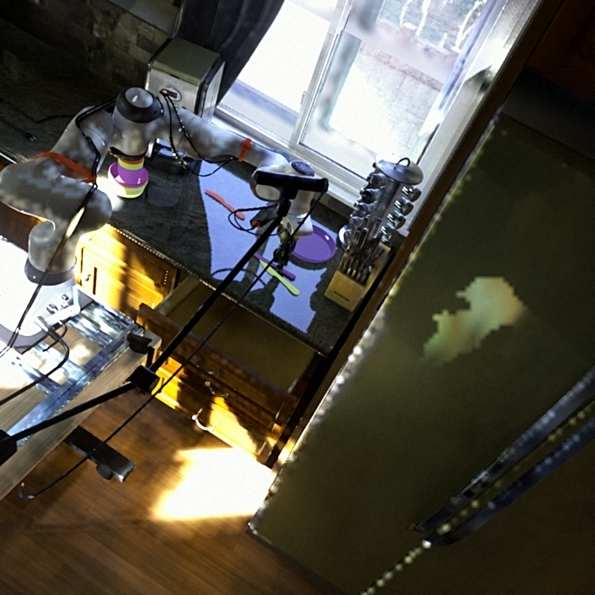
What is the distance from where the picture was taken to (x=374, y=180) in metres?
1.782

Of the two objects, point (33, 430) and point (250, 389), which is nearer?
point (33, 430)

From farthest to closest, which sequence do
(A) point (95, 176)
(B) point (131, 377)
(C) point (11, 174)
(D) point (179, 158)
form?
(D) point (179, 158) → (A) point (95, 176) → (C) point (11, 174) → (B) point (131, 377)

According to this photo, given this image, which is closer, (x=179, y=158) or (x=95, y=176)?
(x=95, y=176)

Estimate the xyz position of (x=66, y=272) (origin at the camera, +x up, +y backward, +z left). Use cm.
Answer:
(6.4, -145.7, 58.4)

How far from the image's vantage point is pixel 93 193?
131.6cm

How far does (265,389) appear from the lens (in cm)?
159.9

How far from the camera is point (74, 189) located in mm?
1307

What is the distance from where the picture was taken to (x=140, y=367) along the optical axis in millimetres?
1128

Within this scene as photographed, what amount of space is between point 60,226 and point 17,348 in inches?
13.16

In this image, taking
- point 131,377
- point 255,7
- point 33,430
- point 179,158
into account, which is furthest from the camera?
point 255,7

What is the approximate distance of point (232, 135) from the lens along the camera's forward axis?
1.642m

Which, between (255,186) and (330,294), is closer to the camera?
(255,186)

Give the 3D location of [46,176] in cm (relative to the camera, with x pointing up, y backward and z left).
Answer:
(27.4, -130.4, 56.7)

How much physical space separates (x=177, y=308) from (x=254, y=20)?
965mm

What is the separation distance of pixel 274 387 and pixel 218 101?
1062mm

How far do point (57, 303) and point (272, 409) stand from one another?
2.117 ft

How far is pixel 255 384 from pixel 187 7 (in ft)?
4.118

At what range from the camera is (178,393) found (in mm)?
2177

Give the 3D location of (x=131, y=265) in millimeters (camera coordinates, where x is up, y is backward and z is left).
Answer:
(102, -1862, 538)

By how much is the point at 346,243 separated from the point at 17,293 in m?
1.042

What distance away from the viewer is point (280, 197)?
159.9 centimetres

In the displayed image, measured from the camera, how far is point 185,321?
1801mm
